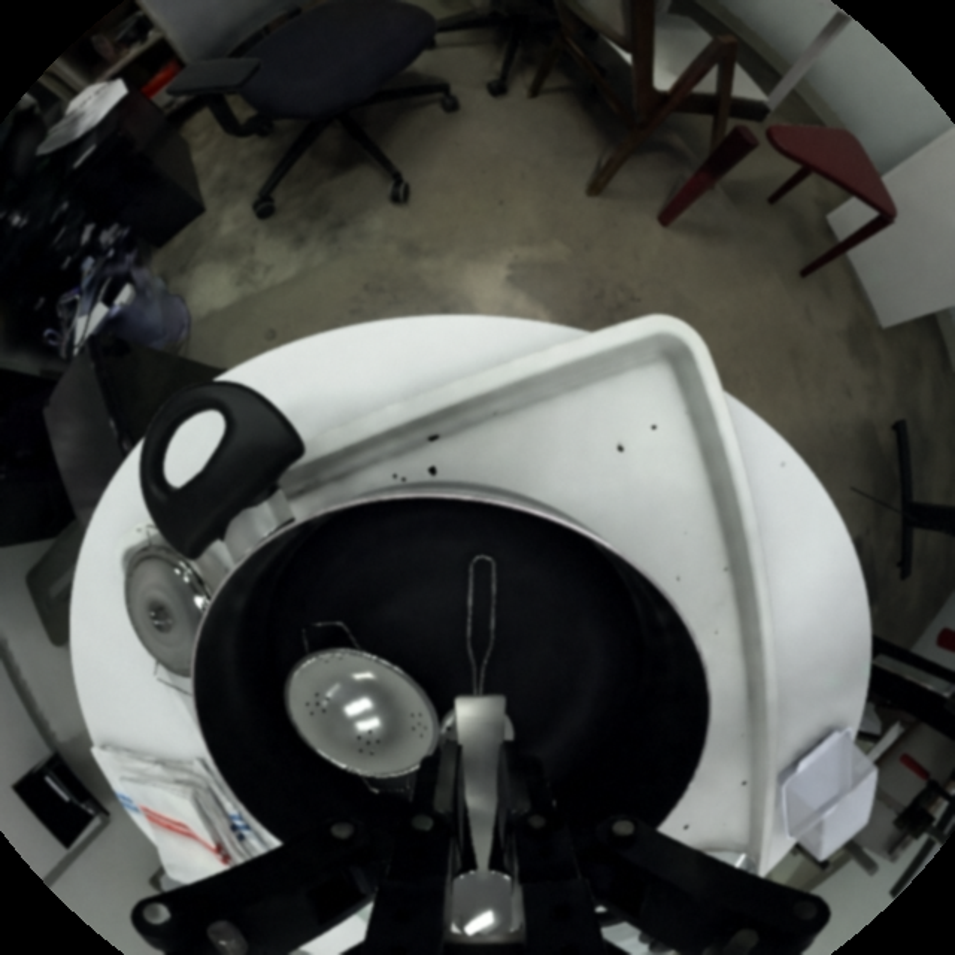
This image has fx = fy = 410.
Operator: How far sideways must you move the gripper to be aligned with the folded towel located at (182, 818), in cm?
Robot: Left: 28.3 cm
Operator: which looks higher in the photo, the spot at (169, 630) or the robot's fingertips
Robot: The spot at (169, 630)
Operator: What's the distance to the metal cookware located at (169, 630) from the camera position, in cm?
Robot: 20.3 cm
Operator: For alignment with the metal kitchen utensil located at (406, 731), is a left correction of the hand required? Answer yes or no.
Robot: Yes
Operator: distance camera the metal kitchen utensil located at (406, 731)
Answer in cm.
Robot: 22.9 cm
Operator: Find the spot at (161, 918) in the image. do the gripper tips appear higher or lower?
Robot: Higher
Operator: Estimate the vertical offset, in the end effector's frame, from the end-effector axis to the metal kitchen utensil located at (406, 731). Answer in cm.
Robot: Down: 6.6 cm
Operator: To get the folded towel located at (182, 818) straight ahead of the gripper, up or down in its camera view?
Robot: Down
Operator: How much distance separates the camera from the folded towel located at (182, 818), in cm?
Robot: 21.9 cm
